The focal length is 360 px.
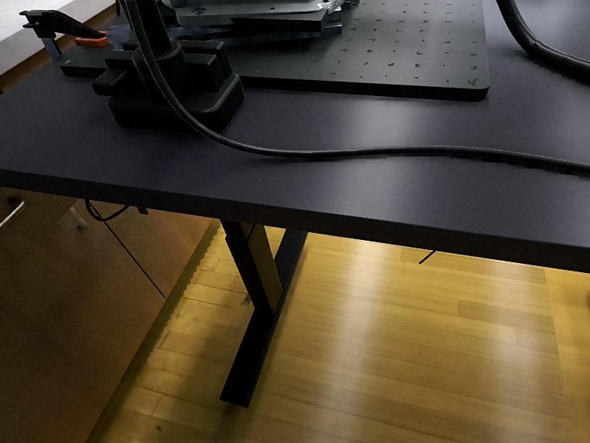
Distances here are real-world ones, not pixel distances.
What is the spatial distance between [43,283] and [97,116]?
1.748 ft

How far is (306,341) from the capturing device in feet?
3.593

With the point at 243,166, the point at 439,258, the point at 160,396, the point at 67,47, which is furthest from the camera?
the point at 439,258

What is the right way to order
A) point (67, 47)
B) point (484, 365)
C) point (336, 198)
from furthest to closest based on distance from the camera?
point (484, 365), point (67, 47), point (336, 198)

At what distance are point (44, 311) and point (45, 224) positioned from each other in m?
0.274

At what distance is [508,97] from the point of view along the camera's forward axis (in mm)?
308

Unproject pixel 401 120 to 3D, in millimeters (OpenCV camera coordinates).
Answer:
(92, -87, 304)

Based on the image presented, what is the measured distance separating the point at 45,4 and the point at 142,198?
0.618m

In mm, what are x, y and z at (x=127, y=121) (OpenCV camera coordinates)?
(-148, -89, 335)

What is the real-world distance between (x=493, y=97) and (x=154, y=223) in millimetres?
930

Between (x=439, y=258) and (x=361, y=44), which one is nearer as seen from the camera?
(x=361, y=44)

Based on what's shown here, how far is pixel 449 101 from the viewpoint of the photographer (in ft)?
1.031

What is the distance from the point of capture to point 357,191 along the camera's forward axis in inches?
10.09

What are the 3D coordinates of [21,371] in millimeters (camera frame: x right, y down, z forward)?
(-518, 284, 731)

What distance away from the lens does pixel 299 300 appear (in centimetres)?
118.7

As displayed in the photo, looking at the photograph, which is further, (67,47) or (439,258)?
(439,258)

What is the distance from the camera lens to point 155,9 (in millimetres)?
275

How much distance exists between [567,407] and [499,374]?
0.550 feet

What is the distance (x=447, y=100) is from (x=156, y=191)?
25.9 cm

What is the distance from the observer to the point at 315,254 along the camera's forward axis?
4.254 feet

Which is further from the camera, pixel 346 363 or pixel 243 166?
pixel 346 363

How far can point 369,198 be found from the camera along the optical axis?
25.0 centimetres

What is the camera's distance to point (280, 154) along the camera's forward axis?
28.3 centimetres
